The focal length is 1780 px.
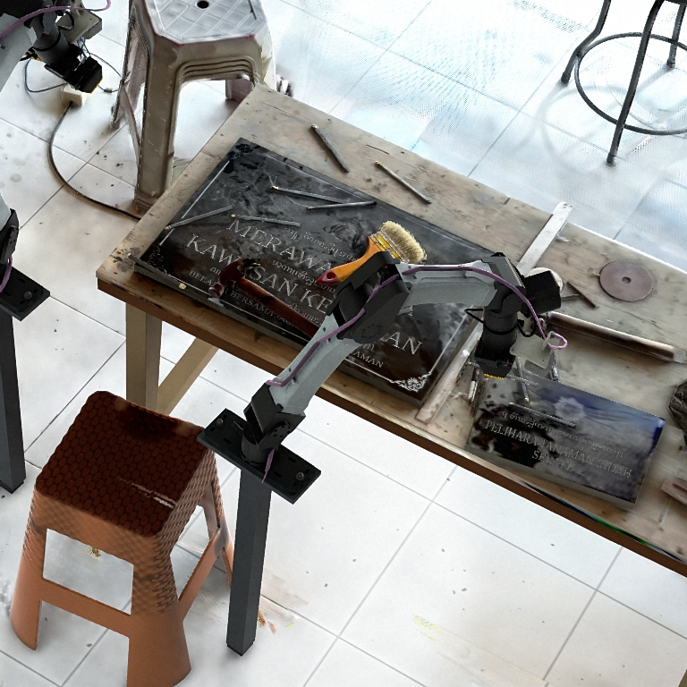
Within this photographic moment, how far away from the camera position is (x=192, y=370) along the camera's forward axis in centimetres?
386.9

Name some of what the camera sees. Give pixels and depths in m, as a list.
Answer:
- brown plastic stool (114,454): 3.320 m
- small stone plaque (606,434): 3.186 m

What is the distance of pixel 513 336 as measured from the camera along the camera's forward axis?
9.985 ft

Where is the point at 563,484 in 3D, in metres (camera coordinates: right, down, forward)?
(0.385, 0.247, 3.128)

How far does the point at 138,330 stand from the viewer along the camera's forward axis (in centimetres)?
348.6

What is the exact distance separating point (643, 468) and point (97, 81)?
46.65 inches

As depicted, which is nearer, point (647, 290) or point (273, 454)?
point (273, 454)

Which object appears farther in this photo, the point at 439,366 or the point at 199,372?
the point at 199,372

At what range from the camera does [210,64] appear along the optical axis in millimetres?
4042

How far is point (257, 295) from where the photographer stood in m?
3.283

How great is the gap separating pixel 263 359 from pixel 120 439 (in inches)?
12.53

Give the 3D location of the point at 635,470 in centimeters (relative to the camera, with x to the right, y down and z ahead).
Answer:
(51.4, 22.4, 314.2)

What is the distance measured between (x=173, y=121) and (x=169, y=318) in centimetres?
92.5

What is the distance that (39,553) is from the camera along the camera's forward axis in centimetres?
336.9

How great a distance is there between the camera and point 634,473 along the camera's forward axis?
3.138m

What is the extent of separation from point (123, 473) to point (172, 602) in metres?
0.279

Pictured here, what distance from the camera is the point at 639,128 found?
4.509 m

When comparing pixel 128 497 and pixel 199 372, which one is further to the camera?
pixel 199 372
